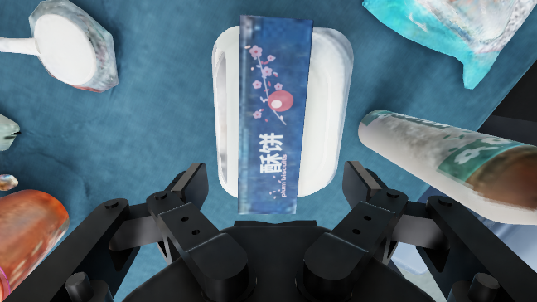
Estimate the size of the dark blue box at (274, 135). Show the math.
Actual size ≈ 17.3 cm
Edge pixels: (274, 213), (276, 17)
Size in pixels = √((276 - 274)² + (213 - 17)²) = 196 px
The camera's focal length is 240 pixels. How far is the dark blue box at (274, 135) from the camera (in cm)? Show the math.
Distance = focal length × actual size / size in pixels = 240 × 17.3 / 196 = 21.2 cm
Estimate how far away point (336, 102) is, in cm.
23.5
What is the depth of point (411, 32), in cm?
27.6
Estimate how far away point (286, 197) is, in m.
0.235
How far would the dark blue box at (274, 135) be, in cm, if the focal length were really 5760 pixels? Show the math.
Distance = focal length × actual size / size in pixels = 5760 × 17.3 / 196 = 508.4 cm
